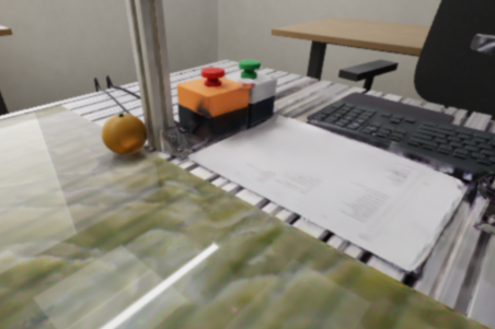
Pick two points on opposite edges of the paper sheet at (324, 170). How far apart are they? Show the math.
Real span ~ 29.5 cm
Endpoints: (244, 130), (440, 228)
Apparent span = sqrt((440 - 244)**2 + (228 - 130)**2) = 219 px
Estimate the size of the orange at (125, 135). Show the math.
Real span ~ 5.6 cm
Endpoints: (108, 118), (139, 149)
Apparent span = sqrt((139 - 108)**2 + (149 - 118)**2) = 44 px
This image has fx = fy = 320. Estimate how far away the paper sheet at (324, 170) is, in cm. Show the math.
Depth = focal length * real span / apparent span = 320 * 29.5 / 219 = 43.1 cm
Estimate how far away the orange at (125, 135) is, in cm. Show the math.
Depth = focal length * real span / apparent span = 320 * 5.6 / 44 = 40.7 cm
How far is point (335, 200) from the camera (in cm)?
36.2
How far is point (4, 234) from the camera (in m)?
0.32
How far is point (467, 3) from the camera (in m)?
1.05
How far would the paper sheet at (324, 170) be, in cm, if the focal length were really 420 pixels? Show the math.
Depth = focal length * real span / apparent span = 420 * 29.5 / 219 = 56.6 cm
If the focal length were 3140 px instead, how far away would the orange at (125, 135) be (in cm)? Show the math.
Depth = focal length * real span / apparent span = 3140 * 5.6 / 44 = 399.6 cm
